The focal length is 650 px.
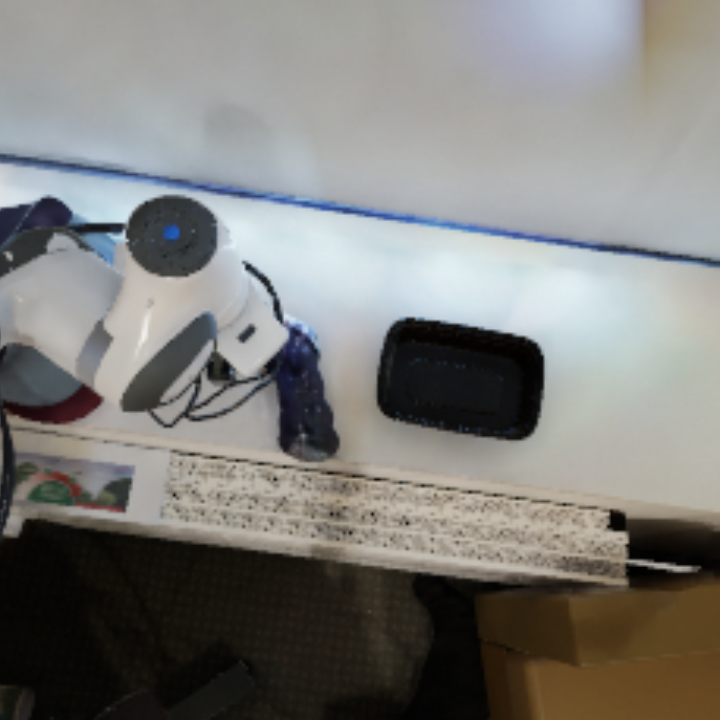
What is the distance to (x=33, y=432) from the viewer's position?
1.030 meters

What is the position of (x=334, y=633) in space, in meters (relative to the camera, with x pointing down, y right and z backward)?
(0.686, -0.067, -1.510)

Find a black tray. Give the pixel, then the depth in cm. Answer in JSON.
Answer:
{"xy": [485, 366], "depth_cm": 93.7}

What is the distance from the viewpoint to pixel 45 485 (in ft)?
3.281

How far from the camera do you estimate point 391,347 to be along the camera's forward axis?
903 millimetres

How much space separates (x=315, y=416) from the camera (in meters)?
0.852

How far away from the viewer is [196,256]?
1.643ft

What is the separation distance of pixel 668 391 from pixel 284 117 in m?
0.640

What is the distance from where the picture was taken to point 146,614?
149.2 centimetres

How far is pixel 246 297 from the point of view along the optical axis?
628 millimetres

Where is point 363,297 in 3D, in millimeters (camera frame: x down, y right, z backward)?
(-78, 0, -964)

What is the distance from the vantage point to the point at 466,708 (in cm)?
138.5
